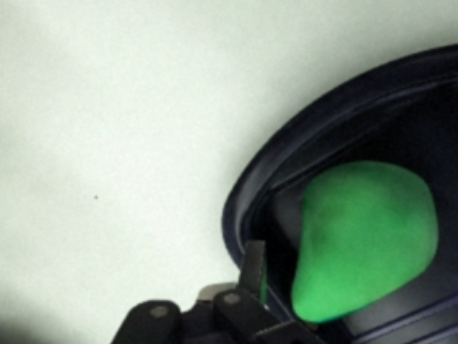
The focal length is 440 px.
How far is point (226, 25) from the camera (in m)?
0.20
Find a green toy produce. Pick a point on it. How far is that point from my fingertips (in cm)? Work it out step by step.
Where the fingertips would meet: at (364, 255), depth ≈ 17.2 cm
Green toy produce: at (346, 255), depth ≈ 16.8 cm
Forward = object depth - fingertip depth = 16.8 - 17.2 = -0.4 cm
Right of the fingertips ≈ -0.7 cm
Down from the fingertips ≈ 0.0 cm
Distance = √(forward² + right² + down²) = √((-0.4)² + (-0.7)² + 0.0²) = 0.8 cm
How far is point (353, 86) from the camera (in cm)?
17.5
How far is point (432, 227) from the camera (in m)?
0.18
